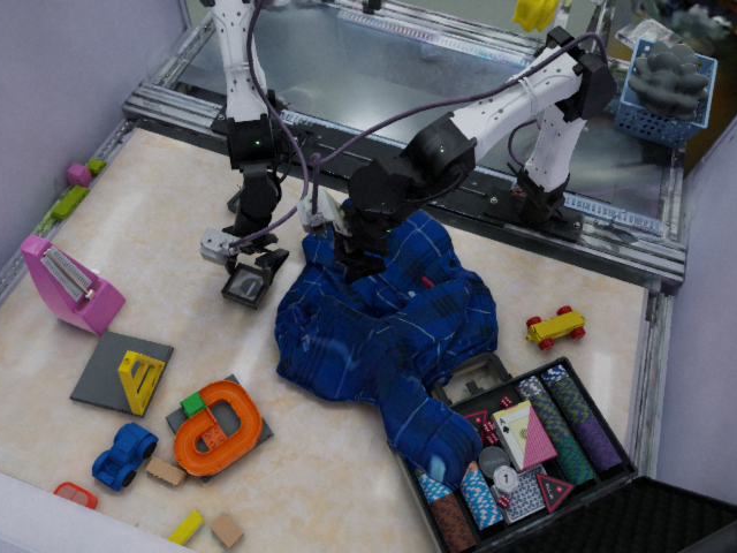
Is the long lime toy brick at (x=63, y=205) in front of the grey building plate at (x=109, y=394), as seen from the camera?
(A) Yes
(B) No

B

From the camera, how far is the surface at (x=682, y=475)?
(A) 89.8 cm
(B) 143.4 cm
(C) 56.2 cm
(D) 35.2 cm

A

Is the blue plaid garment at (x=438, y=313) in excess of 200 cm from the lens?
(A) No
(B) Yes

A

does the surface at (x=580, y=497) sit closer to the lens than the surface at (x=674, y=91) does
(A) No
(B) Yes

B

Let me know the depth of the surface at (x=335, y=482).
(A) 183.3 cm
(B) 366.7 cm
(C) 733.5 cm
(D) 91.7 cm

D

